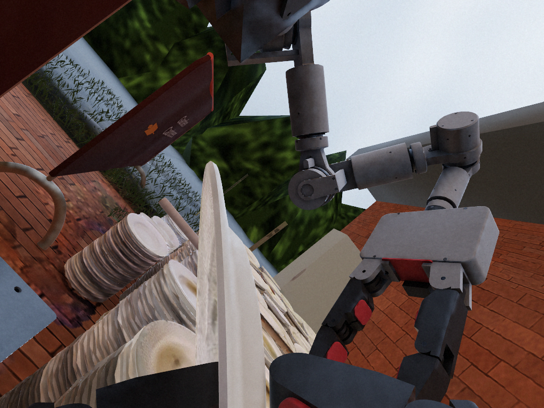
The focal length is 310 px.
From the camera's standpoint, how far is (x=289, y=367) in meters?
0.13

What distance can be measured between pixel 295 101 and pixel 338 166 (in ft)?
0.55

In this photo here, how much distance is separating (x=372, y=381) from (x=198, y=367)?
0.07 m

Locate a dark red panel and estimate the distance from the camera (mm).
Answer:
(147, 127), 1445 mm

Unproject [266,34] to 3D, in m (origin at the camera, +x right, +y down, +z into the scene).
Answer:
(-0.005, -0.173, 0.319)

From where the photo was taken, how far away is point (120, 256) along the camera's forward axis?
1160 millimetres

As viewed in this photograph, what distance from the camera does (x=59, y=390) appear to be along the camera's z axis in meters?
0.59

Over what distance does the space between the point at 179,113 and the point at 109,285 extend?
3.191 feet

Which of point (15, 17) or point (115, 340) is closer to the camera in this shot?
point (115, 340)

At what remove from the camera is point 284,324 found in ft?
5.38

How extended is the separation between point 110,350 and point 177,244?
121.8 centimetres

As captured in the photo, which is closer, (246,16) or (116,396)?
(116,396)

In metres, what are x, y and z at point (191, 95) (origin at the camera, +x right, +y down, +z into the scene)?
(-0.383, -0.517, 1.492)

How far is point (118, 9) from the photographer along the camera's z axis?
42.73 inches

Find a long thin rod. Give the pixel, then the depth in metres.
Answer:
(181,226), 0.911 metres

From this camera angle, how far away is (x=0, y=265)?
16.13 inches

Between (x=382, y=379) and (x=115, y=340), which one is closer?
(x=382, y=379)

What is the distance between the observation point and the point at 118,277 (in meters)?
1.17

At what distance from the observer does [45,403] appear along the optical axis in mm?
110
